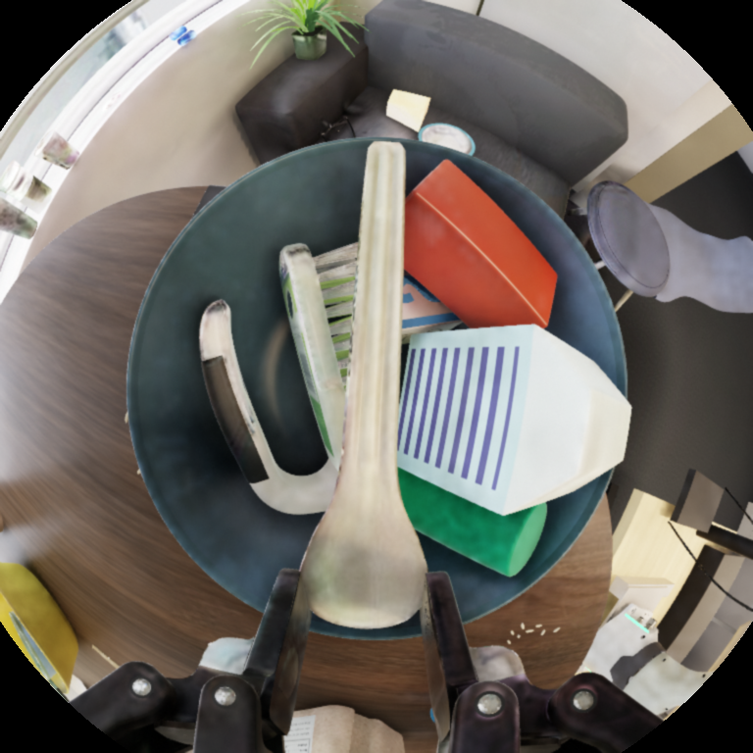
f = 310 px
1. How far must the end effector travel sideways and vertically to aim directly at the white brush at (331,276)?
Left by 1.1 centimeters; up by 9.3 centimeters.
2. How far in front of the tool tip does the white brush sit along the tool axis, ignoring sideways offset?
4.0 centimeters.
